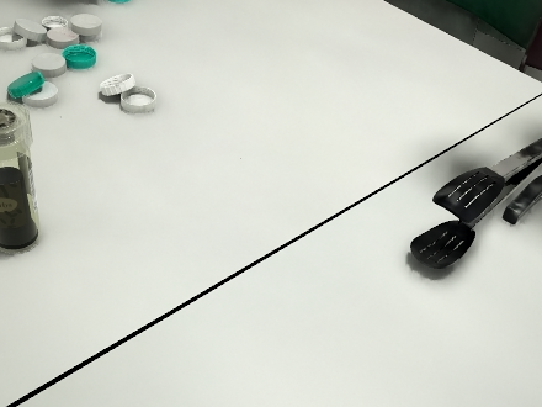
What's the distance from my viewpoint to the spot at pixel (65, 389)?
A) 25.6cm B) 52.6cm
B
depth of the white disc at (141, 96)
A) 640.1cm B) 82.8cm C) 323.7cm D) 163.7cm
B
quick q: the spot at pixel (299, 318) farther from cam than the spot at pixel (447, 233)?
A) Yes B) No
B
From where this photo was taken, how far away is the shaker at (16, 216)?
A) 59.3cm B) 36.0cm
A
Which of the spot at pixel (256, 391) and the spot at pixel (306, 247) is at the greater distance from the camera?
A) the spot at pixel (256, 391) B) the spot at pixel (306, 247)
B
